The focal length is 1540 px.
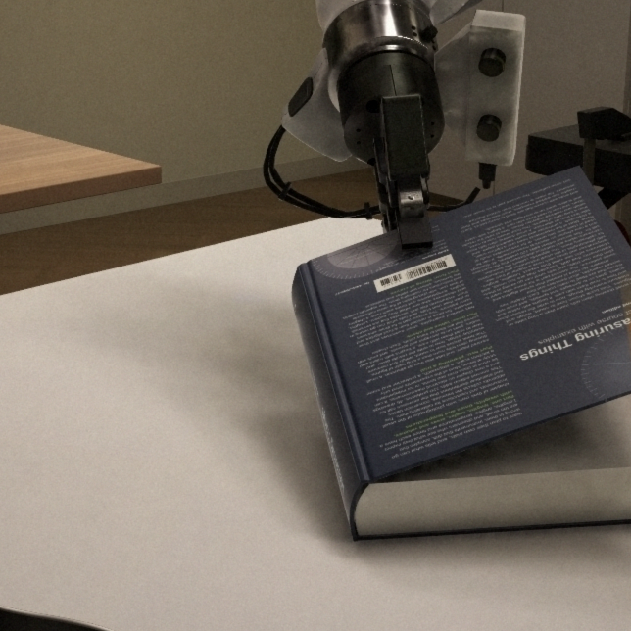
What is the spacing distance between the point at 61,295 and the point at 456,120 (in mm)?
406

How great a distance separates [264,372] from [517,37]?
31.5 cm

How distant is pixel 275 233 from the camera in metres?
1.597

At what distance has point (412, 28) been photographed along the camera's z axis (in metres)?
1.146

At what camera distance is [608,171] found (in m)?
1.544

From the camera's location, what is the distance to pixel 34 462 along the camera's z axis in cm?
101.2

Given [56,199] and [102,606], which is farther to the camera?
[56,199]

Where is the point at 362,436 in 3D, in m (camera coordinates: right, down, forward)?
(0.028, 0.072, 0.913)

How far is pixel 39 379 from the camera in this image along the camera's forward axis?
1165 mm

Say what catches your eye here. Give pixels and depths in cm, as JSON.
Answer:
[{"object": "book", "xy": [469, 437], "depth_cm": 88.5}]

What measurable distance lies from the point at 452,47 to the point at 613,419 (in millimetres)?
330

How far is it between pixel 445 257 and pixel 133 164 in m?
1.245

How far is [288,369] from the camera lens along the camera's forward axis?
1.195 m

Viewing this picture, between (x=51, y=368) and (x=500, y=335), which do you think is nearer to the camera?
(x=500, y=335)

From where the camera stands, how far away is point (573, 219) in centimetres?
101.8

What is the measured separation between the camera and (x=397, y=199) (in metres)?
1.096

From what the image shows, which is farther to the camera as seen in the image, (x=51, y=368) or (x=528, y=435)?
(x=51, y=368)

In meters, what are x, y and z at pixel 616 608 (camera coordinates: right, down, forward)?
(0.163, 0.158, 0.834)
